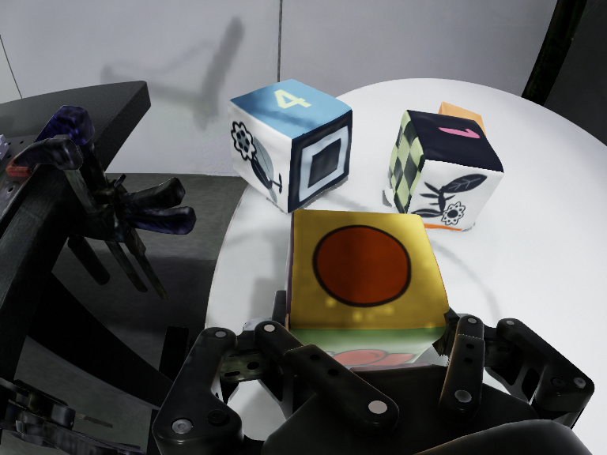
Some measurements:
### What's the straight distance from point (469, 343) over to the blue-topped patterned cube seen at (296, 152)?
[A] 6.6 centimetres
[B] 17.1 centimetres
[C] 10.7 centimetres
[D] 27.5 centimetres
B

### What's the straight distance from point (260, 102) over to point (110, 268)?
[A] 196.1 centimetres
[B] 57.8 centimetres
[C] 106.5 centimetres
[D] 361.2 centimetres
C

### What's the straight distance from point (580, 361) over to point (164, 20)?
[A] 61.9 centimetres
[B] 30.8 centimetres
[C] 250.0 centimetres
[D] 124.4 centimetres
D

### What's the straight distance from point (373, 175) over to point (271, 375)?
[A] 49.3 centimetres
[B] 24.2 centimetres
B

### distance camera the blue-topped patterned cube seen at (296, 152)
[A] 4.7 centimetres
[B] 10.2 centimetres
[C] 22.2 centimetres
C

### Quick one: depth of point (110, 268)?
[A] 60.5 centimetres
[B] 36.4 centimetres
[C] 100.7 centimetres
C

